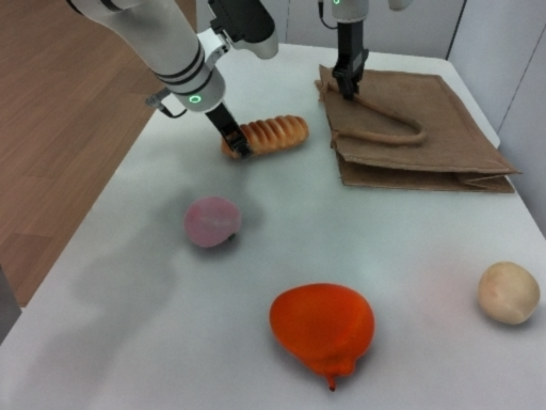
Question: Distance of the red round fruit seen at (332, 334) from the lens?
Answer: ~0.373 m

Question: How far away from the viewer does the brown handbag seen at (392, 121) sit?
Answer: ~0.760 m

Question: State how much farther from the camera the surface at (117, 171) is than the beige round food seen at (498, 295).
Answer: ~0.180 m

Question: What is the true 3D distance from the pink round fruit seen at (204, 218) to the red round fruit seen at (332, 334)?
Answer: ~0.186 m

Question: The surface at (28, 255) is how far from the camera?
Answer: ~1.468 m

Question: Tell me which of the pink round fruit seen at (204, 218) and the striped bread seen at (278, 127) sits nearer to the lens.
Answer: The pink round fruit

